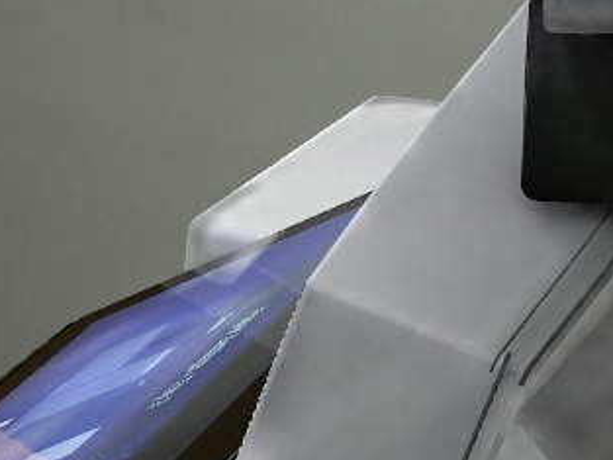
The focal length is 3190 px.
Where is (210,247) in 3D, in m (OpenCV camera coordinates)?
(-0.026, 0.005, 0.877)

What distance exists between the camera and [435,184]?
1.378 feet

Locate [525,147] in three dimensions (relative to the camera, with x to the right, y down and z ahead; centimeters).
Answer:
(2.9, -1.1, 41.9)

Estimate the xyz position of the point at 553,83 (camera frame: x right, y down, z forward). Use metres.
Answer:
(0.032, -0.019, 0.415)

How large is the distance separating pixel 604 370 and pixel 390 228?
0.110ft

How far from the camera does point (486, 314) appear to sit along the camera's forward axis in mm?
390

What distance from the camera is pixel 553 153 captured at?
0.42 m

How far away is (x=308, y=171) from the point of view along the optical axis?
920mm

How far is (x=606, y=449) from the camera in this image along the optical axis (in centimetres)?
39.5

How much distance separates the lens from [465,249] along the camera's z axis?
405mm

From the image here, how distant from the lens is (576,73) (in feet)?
1.36

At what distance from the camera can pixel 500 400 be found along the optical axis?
381mm

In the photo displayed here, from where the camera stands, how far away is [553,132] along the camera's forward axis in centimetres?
41.7
